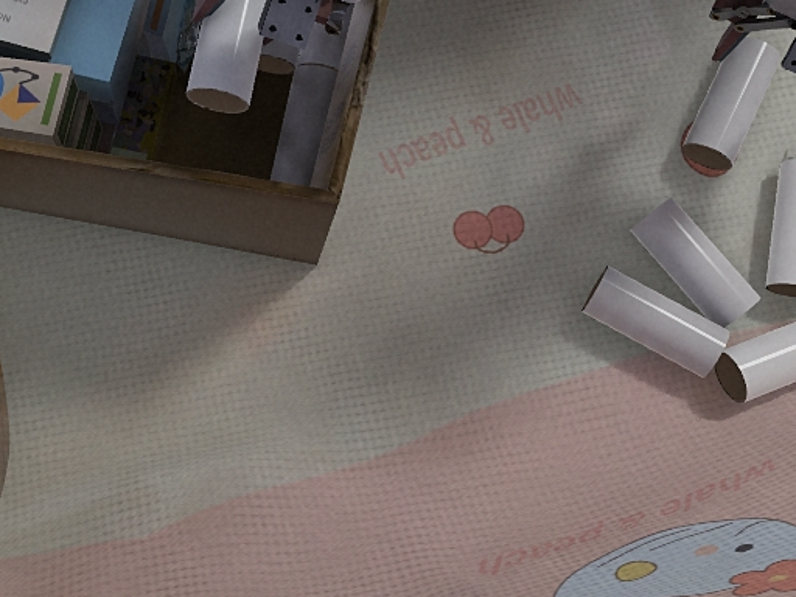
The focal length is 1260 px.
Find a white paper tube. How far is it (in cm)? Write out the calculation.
Pixel: (667, 335)
Opposite edges: (593, 287), (719, 356)
Apparent size = √((719 - 593)² + (356 - 287)²) = 144 px
Physical size ≈ 10.3 cm
Depth = focal length · physical size / apparent size = 1260 · 10.3 / 144 = 90.1 cm
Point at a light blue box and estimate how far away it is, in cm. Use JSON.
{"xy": [87, 22], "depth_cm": 88.8}
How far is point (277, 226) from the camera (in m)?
0.900
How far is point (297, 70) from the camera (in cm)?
99.6
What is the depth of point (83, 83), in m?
0.895
